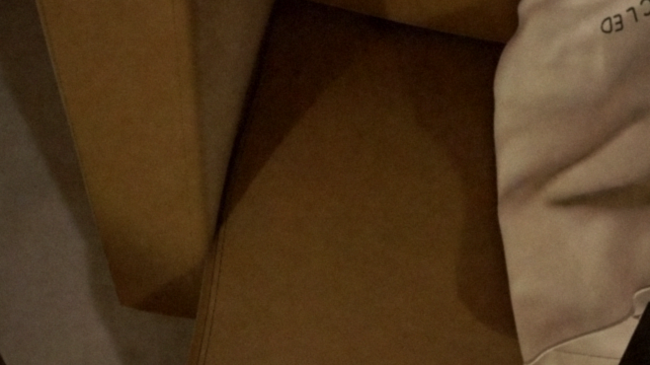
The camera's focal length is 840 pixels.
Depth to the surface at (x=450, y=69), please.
81.7 cm
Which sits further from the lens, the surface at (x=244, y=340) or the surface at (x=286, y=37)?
The surface at (x=286, y=37)
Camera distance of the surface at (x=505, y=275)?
70.7 cm
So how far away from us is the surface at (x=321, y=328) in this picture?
69.9 cm
